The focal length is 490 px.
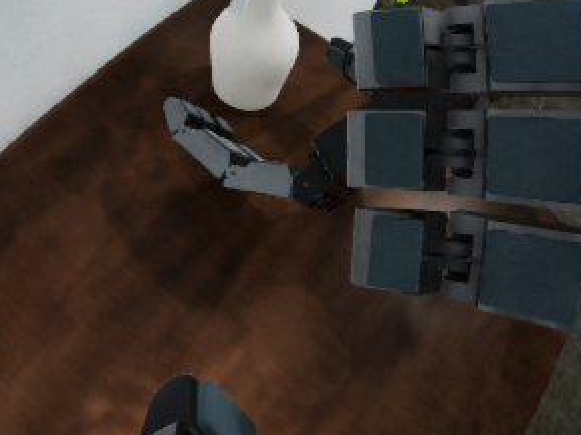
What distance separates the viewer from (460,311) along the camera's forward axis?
488mm

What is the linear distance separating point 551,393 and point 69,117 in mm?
1565

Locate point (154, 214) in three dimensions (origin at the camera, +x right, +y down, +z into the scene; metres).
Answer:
(-0.129, -0.003, 0.457)

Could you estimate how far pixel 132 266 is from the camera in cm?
43.0

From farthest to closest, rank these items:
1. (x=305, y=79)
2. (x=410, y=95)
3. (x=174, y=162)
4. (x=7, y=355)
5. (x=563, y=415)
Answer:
1. (x=563, y=415)
2. (x=305, y=79)
3. (x=174, y=162)
4. (x=7, y=355)
5. (x=410, y=95)

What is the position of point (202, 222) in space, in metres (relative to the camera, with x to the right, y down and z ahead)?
(-0.083, 0.005, 0.464)

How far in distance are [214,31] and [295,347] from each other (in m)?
0.311

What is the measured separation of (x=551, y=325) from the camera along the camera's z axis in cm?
12.5

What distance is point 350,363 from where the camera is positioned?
43.9 cm

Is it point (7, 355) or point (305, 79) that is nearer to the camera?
point (7, 355)

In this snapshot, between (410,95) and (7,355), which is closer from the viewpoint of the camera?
(410,95)

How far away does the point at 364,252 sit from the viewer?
0.513ft

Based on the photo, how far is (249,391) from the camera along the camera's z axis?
407 mm

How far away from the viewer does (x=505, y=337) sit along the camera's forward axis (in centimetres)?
48.8

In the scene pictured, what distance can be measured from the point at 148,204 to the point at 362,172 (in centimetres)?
34.4

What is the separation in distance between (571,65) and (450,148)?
0.048 metres

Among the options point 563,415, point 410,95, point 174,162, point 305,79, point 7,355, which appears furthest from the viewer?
point 563,415

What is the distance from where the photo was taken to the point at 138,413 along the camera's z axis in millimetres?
377

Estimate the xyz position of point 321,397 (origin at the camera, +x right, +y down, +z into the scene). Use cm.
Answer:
(3.2, 15.8, 41.9)

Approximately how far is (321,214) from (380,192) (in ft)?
0.245

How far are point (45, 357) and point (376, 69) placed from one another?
37.0cm

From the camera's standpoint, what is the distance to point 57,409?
14.20 inches
